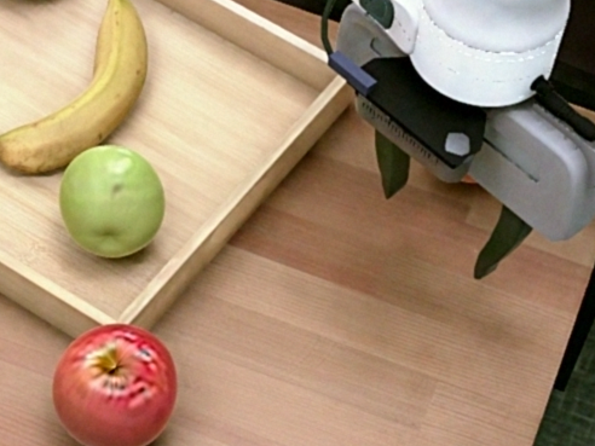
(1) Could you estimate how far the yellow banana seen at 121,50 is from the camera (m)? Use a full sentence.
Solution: The estimated depth of the yellow banana seen at 121,50 from the camera is 1.26 m.
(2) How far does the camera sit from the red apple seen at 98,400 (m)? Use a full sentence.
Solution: The camera sees the red apple seen at 98,400 at a depth of 1.05 m.
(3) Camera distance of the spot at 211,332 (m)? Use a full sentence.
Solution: The spot at 211,332 is at a depth of 1.17 m.
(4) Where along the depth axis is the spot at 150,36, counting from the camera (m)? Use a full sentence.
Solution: Along the camera's viewing axis, the spot at 150,36 is 1.32 m out.
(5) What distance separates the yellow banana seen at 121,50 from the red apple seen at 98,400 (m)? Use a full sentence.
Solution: The straight-line distance between the yellow banana seen at 121,50 and the red apple seen at 98,400 is 0.31 m.
